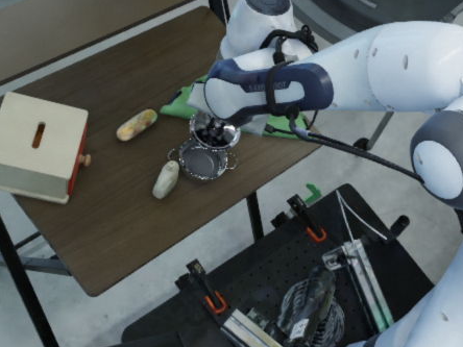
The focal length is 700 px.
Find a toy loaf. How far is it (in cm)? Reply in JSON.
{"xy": [131, 125], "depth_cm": 142.9}
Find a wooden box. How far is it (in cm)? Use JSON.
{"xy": [38, 176], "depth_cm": 125.5}
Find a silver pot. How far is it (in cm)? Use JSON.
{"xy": [190, 159], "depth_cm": 145.7}
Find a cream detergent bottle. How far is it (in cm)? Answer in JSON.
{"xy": [161, 192], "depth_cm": 136.9}
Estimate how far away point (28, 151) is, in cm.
123.9
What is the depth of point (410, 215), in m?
2.448
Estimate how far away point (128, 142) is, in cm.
143.6
